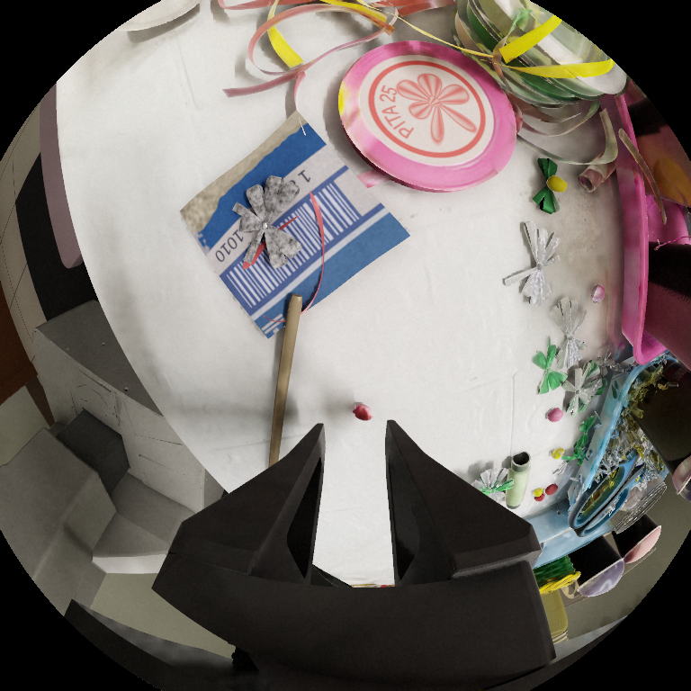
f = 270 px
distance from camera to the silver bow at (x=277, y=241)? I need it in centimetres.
Looks like 9.0 cm.
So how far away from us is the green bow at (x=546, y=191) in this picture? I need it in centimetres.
7.8 cm or so.
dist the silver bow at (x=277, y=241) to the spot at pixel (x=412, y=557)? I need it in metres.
I get 0.121 m.
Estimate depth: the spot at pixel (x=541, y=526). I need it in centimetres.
16.2 cm from the camera.
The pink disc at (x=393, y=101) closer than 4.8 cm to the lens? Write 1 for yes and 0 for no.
0
